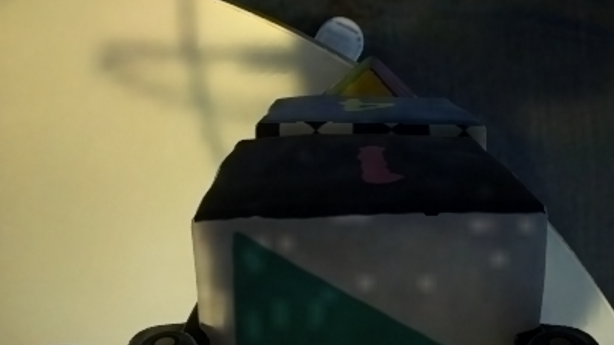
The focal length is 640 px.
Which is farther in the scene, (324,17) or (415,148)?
(324,17)

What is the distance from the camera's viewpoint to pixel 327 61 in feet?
1.168

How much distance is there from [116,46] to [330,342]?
0.896 ft

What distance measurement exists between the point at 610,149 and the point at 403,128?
100.9cm

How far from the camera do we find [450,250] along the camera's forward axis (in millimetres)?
132

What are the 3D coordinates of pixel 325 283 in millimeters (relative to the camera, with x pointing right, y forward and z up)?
(4, 135, -23)

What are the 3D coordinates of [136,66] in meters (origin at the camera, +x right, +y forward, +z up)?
(-0.095, 0.365, 0.060)

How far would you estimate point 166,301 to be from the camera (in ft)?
1.319

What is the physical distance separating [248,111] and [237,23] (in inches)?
1.93

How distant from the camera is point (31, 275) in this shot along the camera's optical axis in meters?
0.404

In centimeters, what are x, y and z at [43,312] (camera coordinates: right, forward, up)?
(-16.4, 41.0, -8.7)

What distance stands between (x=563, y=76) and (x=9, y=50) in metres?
0.920

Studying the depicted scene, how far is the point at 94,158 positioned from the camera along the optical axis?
1.251ft

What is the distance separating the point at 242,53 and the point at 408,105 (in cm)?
14.4

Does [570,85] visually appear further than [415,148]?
Yes

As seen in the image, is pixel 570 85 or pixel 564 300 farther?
pixel 570 85

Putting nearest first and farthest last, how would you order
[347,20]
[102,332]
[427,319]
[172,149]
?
1. [427,319]
2. [172,149]
3. [102,332]
4. [347,20]

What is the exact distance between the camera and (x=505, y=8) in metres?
1.039

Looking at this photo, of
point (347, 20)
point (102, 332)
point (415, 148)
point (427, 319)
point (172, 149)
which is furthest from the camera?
point (347, 20)

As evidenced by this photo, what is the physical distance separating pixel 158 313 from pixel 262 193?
284 millimetres

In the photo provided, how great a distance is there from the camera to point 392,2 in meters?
1.052

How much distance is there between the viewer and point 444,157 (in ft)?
0.551

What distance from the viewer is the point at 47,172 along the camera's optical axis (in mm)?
386
